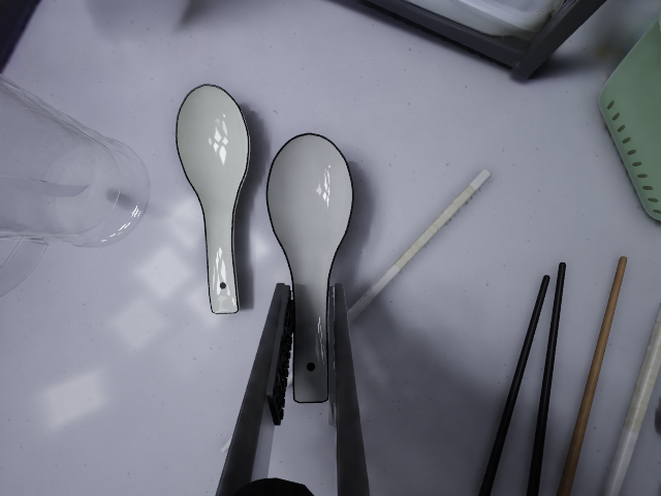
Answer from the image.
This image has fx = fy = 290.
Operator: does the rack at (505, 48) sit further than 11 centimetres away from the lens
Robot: yep
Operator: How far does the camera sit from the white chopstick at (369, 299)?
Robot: 16.7 centimetres
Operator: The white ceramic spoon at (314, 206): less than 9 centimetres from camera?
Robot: nope
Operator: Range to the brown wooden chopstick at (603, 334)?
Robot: 16.3 centimetres
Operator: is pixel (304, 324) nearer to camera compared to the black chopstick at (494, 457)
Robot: yep
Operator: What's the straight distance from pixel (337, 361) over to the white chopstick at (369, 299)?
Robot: 7.1 centimetres
